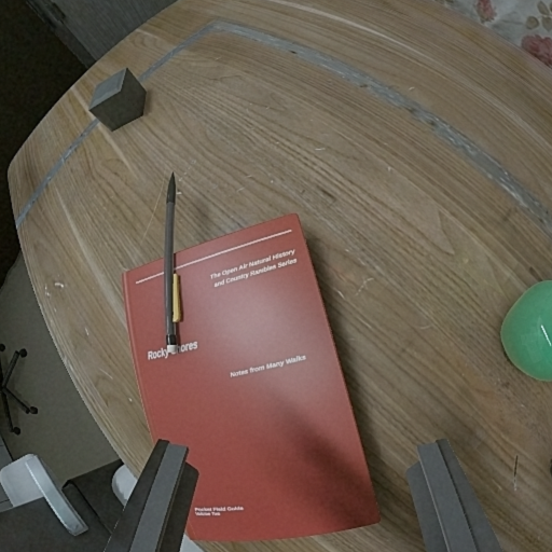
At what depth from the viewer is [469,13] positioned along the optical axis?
0.265 metres

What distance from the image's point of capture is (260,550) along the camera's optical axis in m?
0.195

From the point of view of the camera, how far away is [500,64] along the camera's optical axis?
24.2 centimetres

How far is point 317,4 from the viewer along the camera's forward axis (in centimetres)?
32.5

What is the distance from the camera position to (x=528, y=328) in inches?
5.41

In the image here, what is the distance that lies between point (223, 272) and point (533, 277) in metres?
0.262

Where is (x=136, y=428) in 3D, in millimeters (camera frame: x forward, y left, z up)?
(246, 139, -147)

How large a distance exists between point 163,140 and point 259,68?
145 mm

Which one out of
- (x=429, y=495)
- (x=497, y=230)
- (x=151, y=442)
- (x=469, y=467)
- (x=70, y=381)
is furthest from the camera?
(x=70, y=381)

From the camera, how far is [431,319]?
21.0cm

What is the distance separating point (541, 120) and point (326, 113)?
261 millimetres

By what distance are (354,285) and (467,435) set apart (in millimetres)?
158

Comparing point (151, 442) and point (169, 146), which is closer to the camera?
point (151, 442)

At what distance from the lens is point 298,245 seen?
20.8 centimetres

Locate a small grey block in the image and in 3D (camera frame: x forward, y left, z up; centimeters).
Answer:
(112, 101), at (29.5, 20.8, 21.6)

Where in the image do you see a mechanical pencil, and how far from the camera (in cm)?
(173, 307), 21.3 cm

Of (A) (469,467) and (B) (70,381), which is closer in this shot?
(A) (469,467)

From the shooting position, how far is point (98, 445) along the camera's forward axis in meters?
1.188

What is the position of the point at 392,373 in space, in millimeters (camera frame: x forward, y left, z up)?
(209, -89, -75)

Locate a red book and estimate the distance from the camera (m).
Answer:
(302,481), 0.172 m
